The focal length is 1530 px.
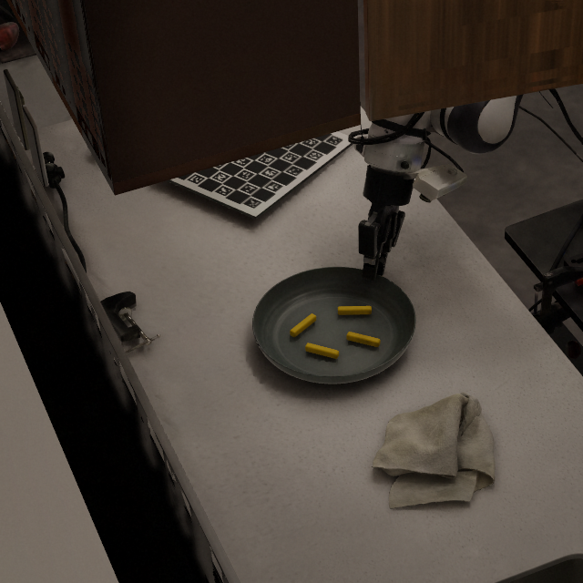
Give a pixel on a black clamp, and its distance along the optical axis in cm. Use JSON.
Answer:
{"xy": [117, 302], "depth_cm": 240.0}

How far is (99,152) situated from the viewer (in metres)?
1.842

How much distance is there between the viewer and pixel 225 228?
256.8 centimetres

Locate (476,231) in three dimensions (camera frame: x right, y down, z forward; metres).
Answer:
(0.470, -0.151, 3.885)

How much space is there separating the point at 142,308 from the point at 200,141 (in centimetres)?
64.0

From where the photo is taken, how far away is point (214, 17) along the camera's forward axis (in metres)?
1.736

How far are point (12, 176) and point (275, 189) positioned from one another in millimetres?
566

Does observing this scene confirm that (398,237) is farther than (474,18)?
Yes

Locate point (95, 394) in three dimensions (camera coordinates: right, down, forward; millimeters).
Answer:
(-450, 237, 3512)

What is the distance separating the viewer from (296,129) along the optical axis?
1.881 meters

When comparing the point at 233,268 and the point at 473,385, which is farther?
the point at 233,268

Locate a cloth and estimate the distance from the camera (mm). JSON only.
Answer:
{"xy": [445, 451], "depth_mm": 2119}

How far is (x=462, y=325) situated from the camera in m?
2.360

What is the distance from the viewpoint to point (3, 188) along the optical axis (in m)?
3.228

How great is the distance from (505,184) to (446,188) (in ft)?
5.757

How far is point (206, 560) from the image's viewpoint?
1.995 metres

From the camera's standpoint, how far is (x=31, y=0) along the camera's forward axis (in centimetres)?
203.4

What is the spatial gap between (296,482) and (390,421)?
172mm

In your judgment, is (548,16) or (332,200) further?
(332,200)
